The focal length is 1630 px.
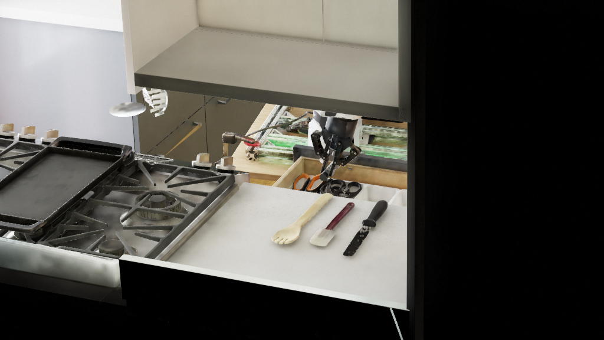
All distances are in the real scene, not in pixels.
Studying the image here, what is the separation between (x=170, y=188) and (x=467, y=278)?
3.677 ft

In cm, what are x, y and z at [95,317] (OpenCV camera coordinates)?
(-47.2, 33.7, 372.7)

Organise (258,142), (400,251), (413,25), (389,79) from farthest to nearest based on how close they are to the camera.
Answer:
1. (258,142)
2. (400,251)
3. (389,79)
4. (413,25)

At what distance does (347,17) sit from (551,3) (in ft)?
1.996

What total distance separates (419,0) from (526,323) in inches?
27.72

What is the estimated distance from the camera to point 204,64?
11.240ft

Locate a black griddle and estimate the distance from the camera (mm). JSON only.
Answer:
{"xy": [34, 180], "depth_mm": 4074}

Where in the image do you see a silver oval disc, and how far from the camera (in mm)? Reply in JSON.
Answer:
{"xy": [120, 109], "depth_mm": 3594}

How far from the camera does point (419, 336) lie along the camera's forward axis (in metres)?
3.422

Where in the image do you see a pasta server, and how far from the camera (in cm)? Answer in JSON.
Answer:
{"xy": [163, 104], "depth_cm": 371.2}

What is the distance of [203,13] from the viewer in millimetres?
3624

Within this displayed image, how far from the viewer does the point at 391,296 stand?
3.621 metres

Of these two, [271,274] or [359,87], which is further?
[271,274]

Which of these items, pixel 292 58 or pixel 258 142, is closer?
pixel 292 58

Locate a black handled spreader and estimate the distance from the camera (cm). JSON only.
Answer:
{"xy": [369, 223], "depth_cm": 392.0}

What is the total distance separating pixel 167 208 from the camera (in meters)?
4.027

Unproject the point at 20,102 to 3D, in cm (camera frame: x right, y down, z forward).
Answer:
(-97.0, -23.3, 561.5)

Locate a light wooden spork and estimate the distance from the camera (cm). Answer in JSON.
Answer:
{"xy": [293, 230], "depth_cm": 391.0}

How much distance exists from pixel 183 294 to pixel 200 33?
1.892ft

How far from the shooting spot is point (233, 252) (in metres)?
3.832

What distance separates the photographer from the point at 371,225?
3.915m

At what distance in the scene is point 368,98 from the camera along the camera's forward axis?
3228mm
